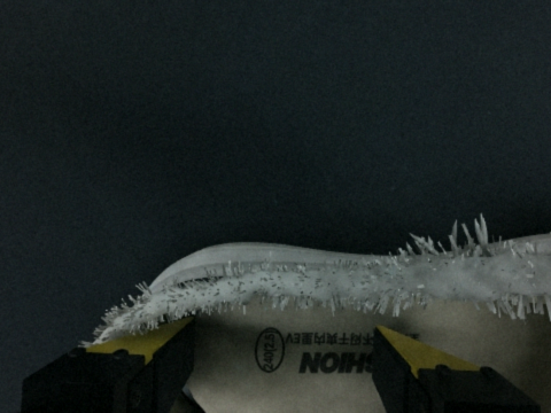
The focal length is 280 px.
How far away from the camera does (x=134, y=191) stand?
13.5 centimetres

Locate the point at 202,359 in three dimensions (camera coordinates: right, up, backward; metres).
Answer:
(-0.028, -0.059, -0.110)

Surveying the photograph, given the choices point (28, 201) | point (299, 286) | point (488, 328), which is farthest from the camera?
point (28, 201)

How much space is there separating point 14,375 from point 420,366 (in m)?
0.172

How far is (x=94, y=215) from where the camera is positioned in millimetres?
135

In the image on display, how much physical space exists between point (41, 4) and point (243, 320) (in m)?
0.173

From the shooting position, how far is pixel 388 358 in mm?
85

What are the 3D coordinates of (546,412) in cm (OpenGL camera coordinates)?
(11.5, -8.8, -11.4)

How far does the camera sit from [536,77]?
0.131m

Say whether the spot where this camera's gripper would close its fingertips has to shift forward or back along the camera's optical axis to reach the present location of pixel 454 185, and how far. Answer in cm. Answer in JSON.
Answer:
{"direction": "forward", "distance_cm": 2.4}

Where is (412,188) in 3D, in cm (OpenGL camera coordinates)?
(6.6, 0.8, -13.2)

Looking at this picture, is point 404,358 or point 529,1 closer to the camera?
point 404,358

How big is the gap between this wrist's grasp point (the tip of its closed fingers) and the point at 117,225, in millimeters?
93

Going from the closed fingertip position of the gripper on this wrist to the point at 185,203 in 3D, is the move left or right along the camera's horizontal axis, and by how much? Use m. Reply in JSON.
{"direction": "left", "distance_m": 0.045}

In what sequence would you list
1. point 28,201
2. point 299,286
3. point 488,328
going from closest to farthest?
point 299,286 → point 488,328 → point 28,201

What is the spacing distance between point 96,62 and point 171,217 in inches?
3.19

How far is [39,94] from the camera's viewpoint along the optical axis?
137 mm

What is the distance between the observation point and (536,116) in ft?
0.430

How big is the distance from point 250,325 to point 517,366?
11.5 cm

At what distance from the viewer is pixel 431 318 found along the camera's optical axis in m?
0.114

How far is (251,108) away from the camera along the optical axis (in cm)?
13.4

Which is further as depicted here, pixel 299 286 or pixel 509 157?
pixel 509 157

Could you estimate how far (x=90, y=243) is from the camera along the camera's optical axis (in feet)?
0.441

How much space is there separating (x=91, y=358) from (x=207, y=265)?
0.043m

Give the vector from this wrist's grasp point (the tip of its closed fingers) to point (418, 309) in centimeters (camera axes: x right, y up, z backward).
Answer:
(5.6, 1.3, -0.7)

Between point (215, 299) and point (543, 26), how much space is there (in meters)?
0.195

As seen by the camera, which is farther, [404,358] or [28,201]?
[28,201]
